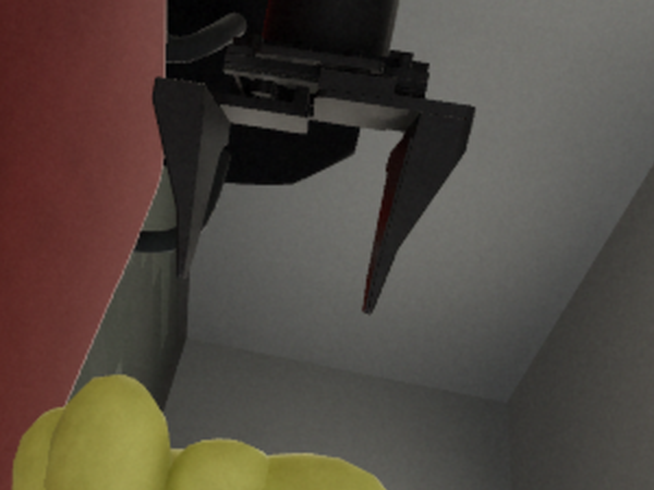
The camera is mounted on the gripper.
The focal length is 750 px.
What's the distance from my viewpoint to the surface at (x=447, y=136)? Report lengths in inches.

12.0 inches

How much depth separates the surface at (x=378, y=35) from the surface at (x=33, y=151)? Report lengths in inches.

6.9 inches

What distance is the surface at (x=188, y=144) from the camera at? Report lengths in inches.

11.9 inches

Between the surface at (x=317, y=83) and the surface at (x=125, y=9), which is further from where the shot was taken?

the surface at (x=125, y=9)

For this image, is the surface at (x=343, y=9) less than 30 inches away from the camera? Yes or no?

yes

